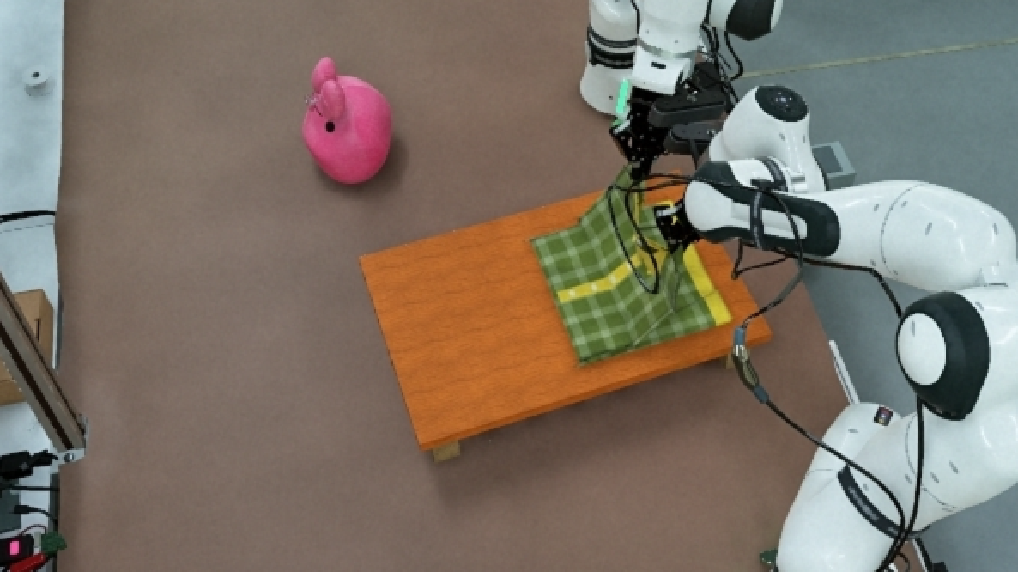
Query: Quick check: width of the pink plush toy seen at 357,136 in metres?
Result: 0.16 m
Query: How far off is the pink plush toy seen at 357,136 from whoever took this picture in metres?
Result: 2.16 m
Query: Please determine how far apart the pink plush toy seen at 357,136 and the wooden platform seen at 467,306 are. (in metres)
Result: 0.41 m
